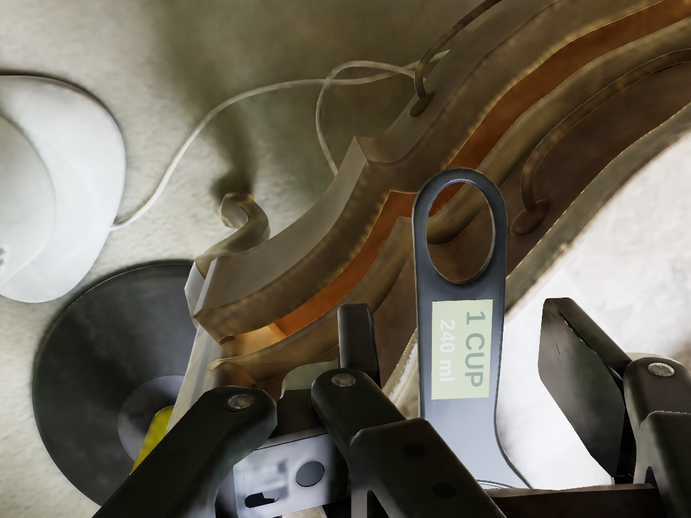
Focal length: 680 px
Which object has the greater depth, the black measuring cup at pixel (471, 357) or point (28, 342)? Answer in a sentence. -> Between point (28, 342) and the black measuring cup at pixel (471, 357), the one that lies farther from the camera is point (28, 342).
ok so point (374, 393) and point (139, 502), which one is further away from the camera in this shot
Answer in a sentence. -> Of point (374, 393) and point (139, 502), the one with the larger depth is point (374, 393).
Which sits in front relative to the camera, point (433, 292) or point (31, 409)? Answer in a sentence. -> Comparing point (433, 292) with point (31, 409), the nearer to the camera is point (433, 292).
Which of point (125, 330) or point (662, 233) is the shorter distance from the camera? Answer in a sentence. -> Looking at point (125, 330) and point (662, 233), what sits nearer the lens is point (662, 233).
